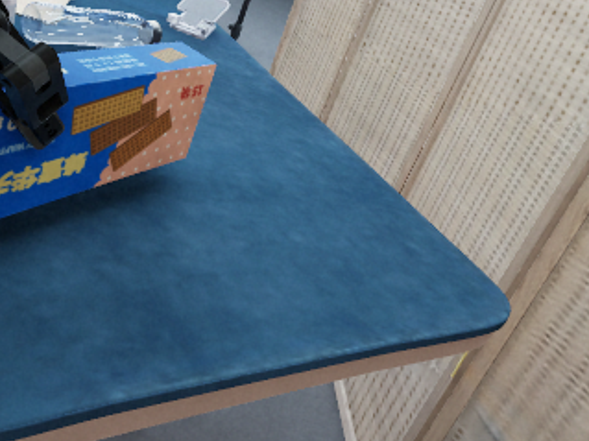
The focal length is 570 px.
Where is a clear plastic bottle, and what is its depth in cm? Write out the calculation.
Location: (137, 30)
Endpoints: (22, 19), (152, 36)
Size in pixels = sqrt((152 - 22)**2 + (36 - 19)**2) = 131 px
Physical size ~ 16.1 cm
Depth = focal length * physical size / size in pixels = 570 * 16.1 / 131 = 70.1 cm
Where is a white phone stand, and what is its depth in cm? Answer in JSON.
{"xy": [194, 17], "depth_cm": 98.8}
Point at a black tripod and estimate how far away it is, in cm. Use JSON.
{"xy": [237, 26], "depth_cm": 189.7}
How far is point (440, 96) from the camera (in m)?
1.33
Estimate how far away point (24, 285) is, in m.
0.36
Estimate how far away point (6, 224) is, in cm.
39.7
